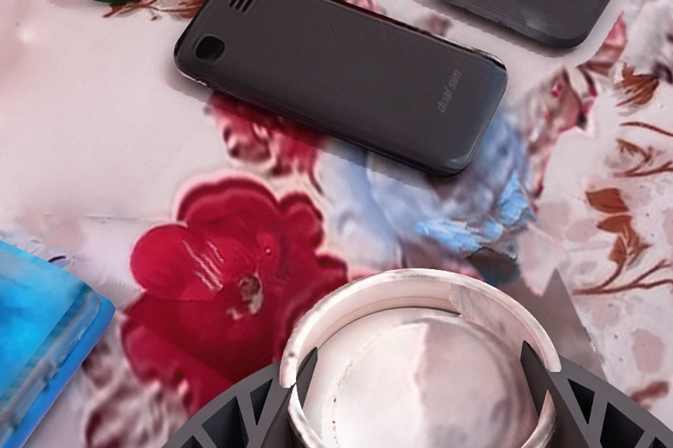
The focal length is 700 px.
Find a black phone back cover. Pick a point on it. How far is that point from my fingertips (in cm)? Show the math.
Where the fingertips would meet: pixel (417, 363), depth ≈ 17.0 cm
Black phone back cover: pixel (243, 47), depth ≈ 23.6 cm
Forward = object depth − fingertip depth = 23.6 − 17.0 = 6.6 cm
Right of the fingertips ≈ -5.6 cm
Down from the fingertips ≈ -9.9 cm
Total distance = √(forward² + right² + down²) = √(6.6² + (-5.6)² + (-9.9)²) = 13.2 cm
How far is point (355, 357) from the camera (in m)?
0.170
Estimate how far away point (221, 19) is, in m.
0.240
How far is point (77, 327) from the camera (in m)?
0.195
